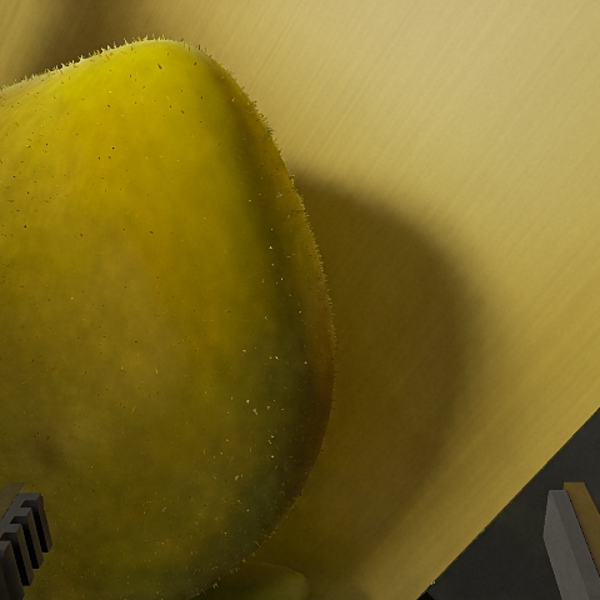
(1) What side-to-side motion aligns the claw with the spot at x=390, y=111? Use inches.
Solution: From here, 0.8 in right.
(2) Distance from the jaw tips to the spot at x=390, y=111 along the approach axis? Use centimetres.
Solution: About 16.0 cm, forward only.
